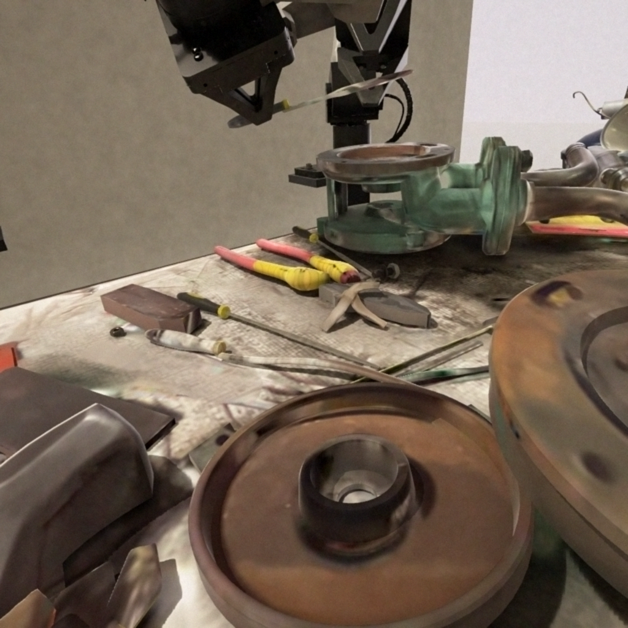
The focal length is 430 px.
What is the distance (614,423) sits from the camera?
10.1cm

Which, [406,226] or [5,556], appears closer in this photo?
[5,556]

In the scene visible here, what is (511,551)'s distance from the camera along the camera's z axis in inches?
4.21

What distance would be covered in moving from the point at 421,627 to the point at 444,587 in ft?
0.065

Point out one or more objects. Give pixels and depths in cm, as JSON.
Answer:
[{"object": "brown block", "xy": [165, 314], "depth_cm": 26.1}, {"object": "green pump housing", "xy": [455, 198], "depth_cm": 33.4}, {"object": "pliers", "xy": [348, 279], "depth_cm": 29.3}]

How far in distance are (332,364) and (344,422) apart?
36 millimetres

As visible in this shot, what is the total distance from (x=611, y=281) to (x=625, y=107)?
1.743 ft

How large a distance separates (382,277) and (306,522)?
209 millimetres

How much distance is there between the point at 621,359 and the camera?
12.4cm

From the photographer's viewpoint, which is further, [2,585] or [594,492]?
[2,585]

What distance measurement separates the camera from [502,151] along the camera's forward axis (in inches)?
12.51

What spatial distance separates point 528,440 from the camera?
0.326 feet

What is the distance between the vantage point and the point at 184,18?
244mm

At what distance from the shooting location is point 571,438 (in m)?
0.097

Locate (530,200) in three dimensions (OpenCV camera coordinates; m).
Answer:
(0.160, -0.084, 0.320)

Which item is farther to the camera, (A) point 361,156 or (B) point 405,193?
(A) point 361,156

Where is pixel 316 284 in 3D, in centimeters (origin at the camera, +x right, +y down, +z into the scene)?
(0.1, -2.0, 29.5)

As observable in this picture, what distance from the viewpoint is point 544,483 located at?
0.331ft
